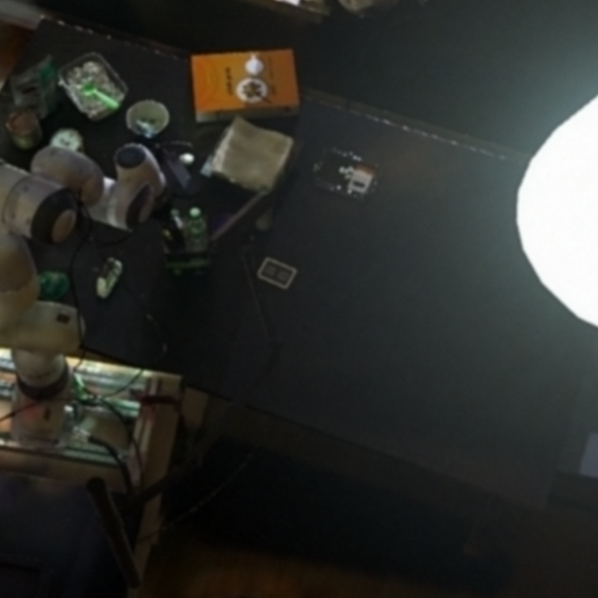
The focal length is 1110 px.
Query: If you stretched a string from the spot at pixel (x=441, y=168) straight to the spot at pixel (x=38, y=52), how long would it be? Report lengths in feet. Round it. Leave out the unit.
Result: 4
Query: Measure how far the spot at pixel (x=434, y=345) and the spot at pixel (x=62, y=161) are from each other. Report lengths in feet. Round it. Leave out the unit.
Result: 4
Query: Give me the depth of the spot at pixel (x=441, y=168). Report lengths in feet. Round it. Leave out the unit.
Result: 10
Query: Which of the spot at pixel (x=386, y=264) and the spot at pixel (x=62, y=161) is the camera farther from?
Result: spot at pixel (x=386, y=264)
